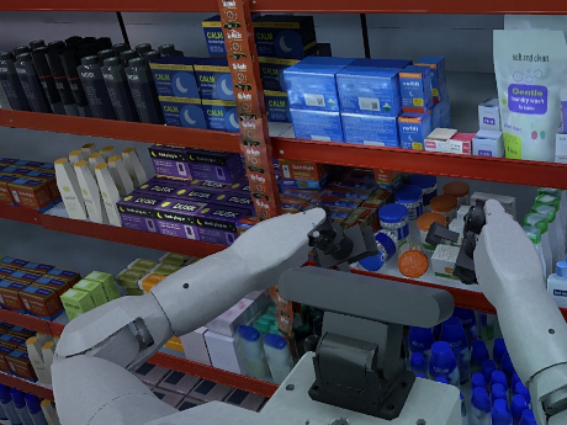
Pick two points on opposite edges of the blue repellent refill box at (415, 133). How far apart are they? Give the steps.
Physical size ≈ 7.2 cm
Edge pixels: (413, 113), (417, 150)
Apparent size = √((417 - 413)² + (150 - 113)²) = 37 px
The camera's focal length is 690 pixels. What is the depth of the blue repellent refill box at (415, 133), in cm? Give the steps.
Depth = focal length · physical size / apparent size = 690 · 7.2 / 37 = 134.3 cm
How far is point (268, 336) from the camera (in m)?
1.673
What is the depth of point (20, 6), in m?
1.624
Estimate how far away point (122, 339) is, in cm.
110.2
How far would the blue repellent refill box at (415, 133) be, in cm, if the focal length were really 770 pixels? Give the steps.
Depth = focal length · physical size / apparent size = 770 · 7.2 / 37 = 149.8 cm
